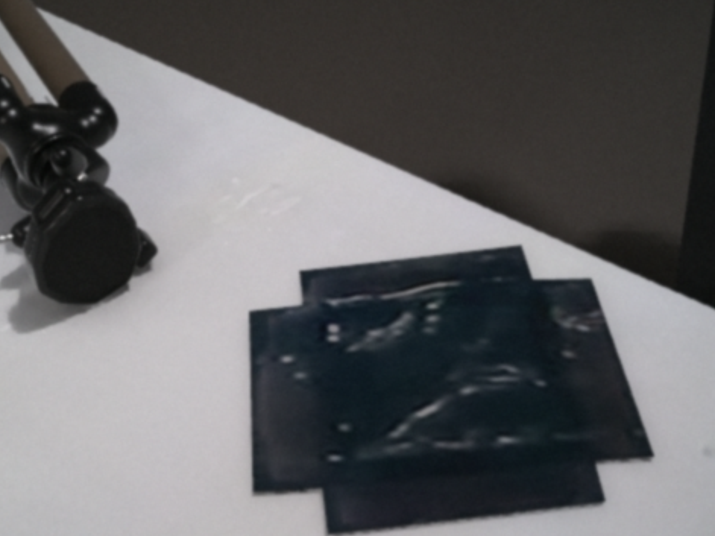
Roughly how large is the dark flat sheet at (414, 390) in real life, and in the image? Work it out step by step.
Actual size ≈ 15.1 cm
Edges: (250, 410), (622, 366)
Size in the image = √((622 − 250)² + (410 − 366)²) = 375 px
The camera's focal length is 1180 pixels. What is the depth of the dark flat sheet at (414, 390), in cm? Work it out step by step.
Depth = focal length × actual size / size in the image = 1180 × 15.1 / 375 = 47.5 cm
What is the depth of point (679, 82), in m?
1.892
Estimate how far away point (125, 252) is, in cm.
52.4
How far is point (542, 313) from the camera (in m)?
0.503
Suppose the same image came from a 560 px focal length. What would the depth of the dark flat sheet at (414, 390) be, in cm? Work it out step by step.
Depth = focal length × actual size / size in the image = 560 × 15.1 / 375 = 22.5 cm
